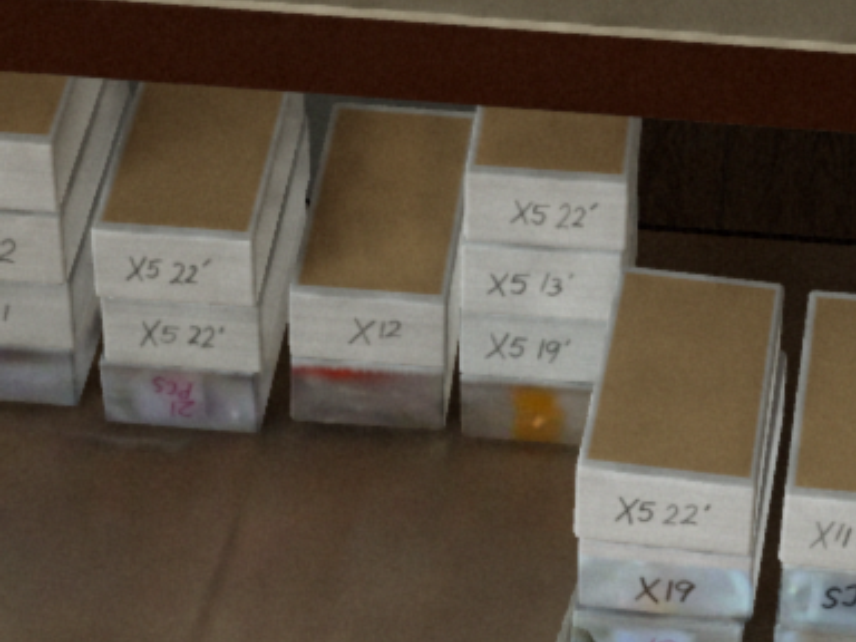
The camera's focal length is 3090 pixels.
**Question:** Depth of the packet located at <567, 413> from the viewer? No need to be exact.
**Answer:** 1.8 m

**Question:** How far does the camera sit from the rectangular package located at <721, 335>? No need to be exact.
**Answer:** 1.7 m

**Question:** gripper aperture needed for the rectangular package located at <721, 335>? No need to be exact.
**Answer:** 0.1 m

